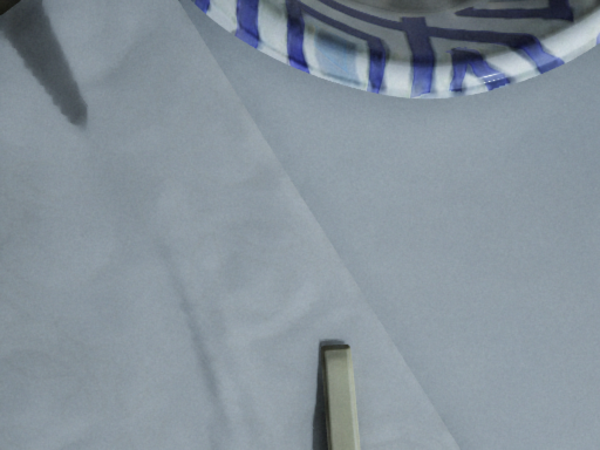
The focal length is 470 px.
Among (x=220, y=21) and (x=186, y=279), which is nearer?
(x=220, y=21)

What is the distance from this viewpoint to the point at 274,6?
0.367 feet

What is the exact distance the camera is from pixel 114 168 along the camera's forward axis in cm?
15.7

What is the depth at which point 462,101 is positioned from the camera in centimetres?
15.0

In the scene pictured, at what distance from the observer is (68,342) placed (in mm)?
177

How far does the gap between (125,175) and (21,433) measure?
118mm

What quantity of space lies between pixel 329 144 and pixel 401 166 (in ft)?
0.081

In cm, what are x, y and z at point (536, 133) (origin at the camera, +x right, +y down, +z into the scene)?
(7.6, -3.0, 15.2)

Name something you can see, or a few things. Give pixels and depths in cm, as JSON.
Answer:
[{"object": "cream spoon", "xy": [340, 394], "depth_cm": 17.5}]

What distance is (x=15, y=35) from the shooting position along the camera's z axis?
5.69 inches

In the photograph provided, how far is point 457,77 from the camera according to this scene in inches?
4.46

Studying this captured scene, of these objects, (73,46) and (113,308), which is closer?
(73,46)

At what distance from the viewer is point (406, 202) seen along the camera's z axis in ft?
0.524

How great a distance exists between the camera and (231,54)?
14.8cm

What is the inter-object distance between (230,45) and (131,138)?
1.73 inches

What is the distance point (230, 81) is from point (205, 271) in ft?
0.213

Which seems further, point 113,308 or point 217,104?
point 113,308

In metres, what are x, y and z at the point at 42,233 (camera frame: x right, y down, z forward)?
(-0.089, 0.003, 0.164)
